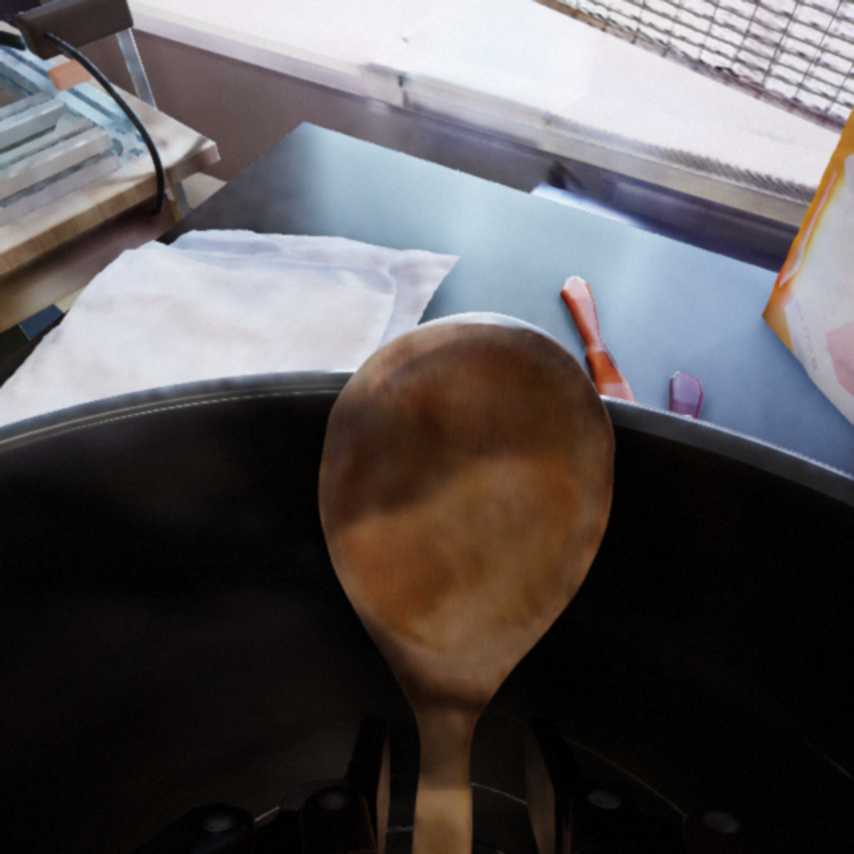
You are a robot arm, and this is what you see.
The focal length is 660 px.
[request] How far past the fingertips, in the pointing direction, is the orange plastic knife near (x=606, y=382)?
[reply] About 29.7 cm.
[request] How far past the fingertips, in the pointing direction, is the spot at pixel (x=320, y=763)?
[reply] About 5.0 cm.
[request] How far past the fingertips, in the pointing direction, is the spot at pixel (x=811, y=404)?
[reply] About 29.1 cm.
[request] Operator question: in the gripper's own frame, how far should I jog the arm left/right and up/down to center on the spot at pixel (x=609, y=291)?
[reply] The sideways and vertical offset from the gripper's axis to the spot at pixel (x=609, y=291) is 13.7 cm right and 19.6 cm up.
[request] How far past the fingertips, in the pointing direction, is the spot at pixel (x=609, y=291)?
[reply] About 35.6 cm.
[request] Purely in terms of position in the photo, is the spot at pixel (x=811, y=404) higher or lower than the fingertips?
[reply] In the photo, the spot at pixel (x=811, y=404) appears higher than the fingertips.
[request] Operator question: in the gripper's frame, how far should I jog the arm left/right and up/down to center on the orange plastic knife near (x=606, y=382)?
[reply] Move the gripper 11.9 cm right and 11.9 cm up.
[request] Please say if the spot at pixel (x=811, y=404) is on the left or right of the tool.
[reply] Right, no doubt.
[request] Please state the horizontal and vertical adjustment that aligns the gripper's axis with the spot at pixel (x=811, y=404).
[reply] To center the spot at pixel (x=811, y=404) on the tool axis, the gripper moves 25.9 cm right and 10.2 cm up.
